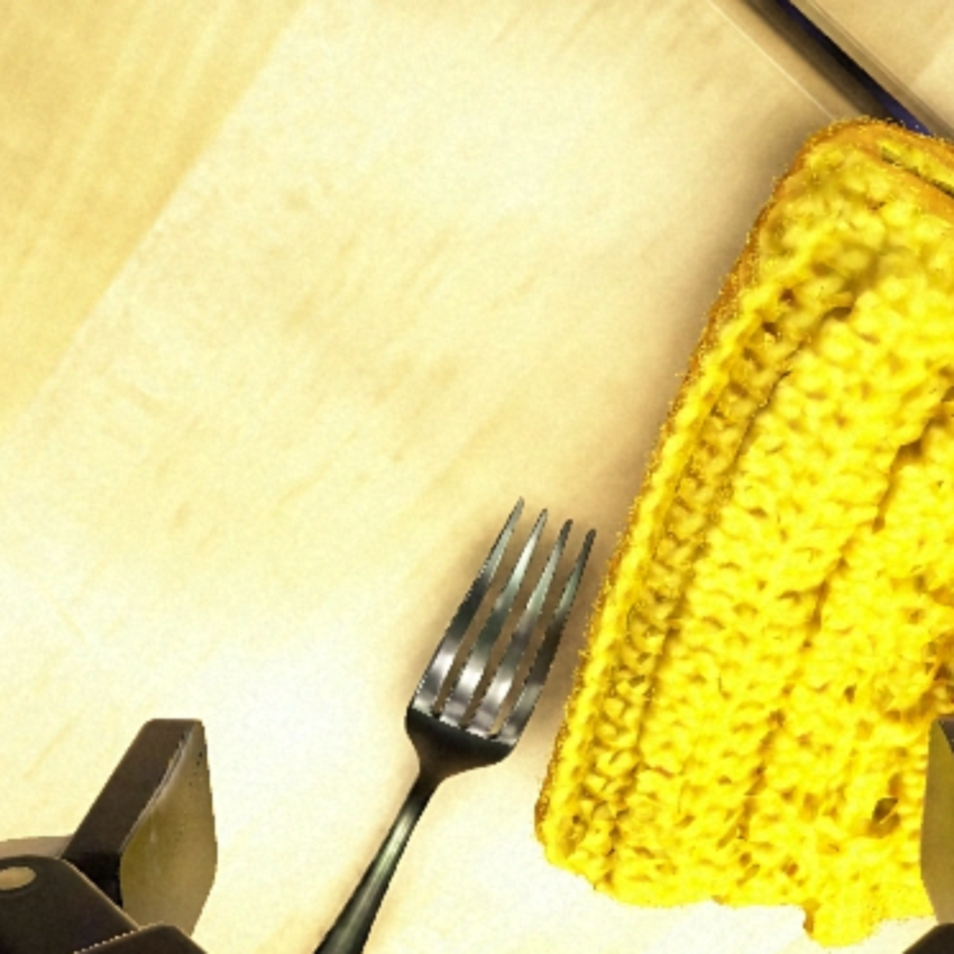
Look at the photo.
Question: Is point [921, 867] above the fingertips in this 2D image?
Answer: No.

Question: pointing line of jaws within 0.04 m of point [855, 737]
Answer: No.

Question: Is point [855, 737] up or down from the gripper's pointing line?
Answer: Down.

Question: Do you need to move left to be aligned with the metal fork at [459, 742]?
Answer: Yes.

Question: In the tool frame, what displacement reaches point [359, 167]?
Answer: 0.043 m to the left, 0.066 m up, 0.132 m forward.

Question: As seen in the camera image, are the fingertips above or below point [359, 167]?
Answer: Below.

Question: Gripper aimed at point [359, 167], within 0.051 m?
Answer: No.

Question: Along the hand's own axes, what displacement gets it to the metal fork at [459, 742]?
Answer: 0.028 m to the left, 0.065 m down, 0.143 m forward.

